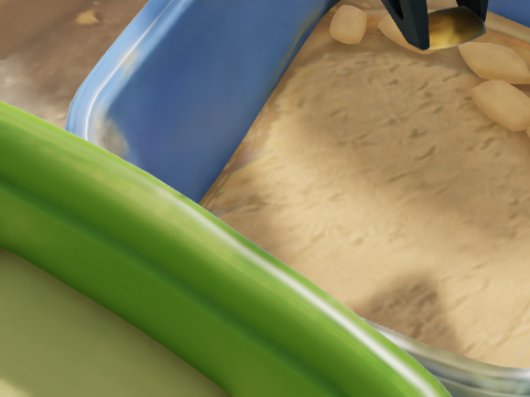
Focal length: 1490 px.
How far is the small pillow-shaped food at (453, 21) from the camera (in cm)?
64.9
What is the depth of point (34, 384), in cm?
65.4
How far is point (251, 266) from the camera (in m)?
0.580
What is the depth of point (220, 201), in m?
0.753
